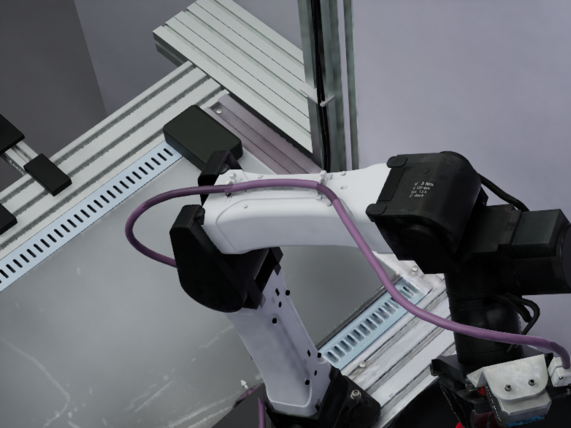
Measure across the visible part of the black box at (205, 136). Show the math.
Physical size ≈ 6.6 cm
Endpoints: (187, 160), (218, 121)
Size in the image = √((218 - 187)² + (160 - 121)²) = 50 px
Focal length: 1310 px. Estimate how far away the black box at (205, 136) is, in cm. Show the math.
Depth = focal length · physical size / size in the image = 1310 · 6.6 / 50 = 172.9 cm
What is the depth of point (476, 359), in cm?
109.4
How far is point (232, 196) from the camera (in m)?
1.135
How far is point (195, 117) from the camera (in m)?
1.775
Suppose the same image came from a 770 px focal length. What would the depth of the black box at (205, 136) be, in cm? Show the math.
Depth = focal length · physical size / size in the image = 770 · 6.6 / 50 = 101.6 cm
